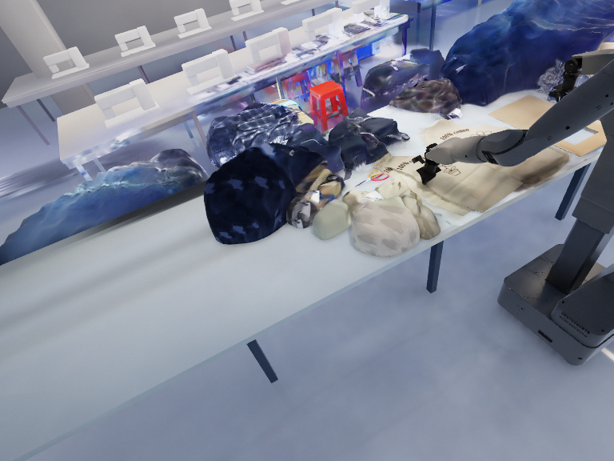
Farther one, the point at (251, 141) or the point at (580, 294)? Return JSON. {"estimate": "point at (251, 141)"}
Checking: how far is the beige fabric bundles at (414, 202) from my camera right now, in metres? Return JSON. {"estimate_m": 1.54}
how far between the point at (544, 264) and the beige fabric bundles at (414, 202)
Measure in metres. Return JSON. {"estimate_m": 1.01}
please estimate depth for the point at (530, 1)
Measure in metres. Return JSON. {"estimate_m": 2.32}
Estimate the camera's range to the point at (336, 156). Measure in metres. Return JSON. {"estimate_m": 1.95}
The point at (374, 223) is how far from the camera, in metres? Return JSON. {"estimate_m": 1.48}
